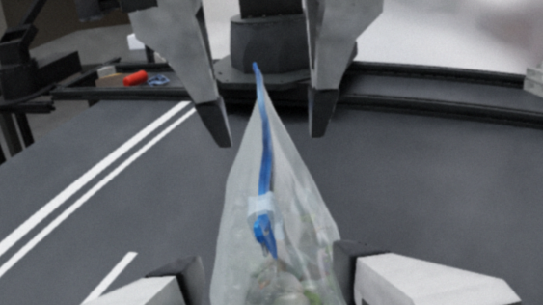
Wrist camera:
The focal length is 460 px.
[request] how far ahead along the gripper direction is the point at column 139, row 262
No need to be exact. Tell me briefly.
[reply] Close to 17 centimeters.
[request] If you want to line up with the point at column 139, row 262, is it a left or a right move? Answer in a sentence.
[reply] I'd say left.
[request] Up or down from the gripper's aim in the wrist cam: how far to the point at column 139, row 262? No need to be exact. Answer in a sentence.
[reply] That's 12 centimeters down, gripper frame.
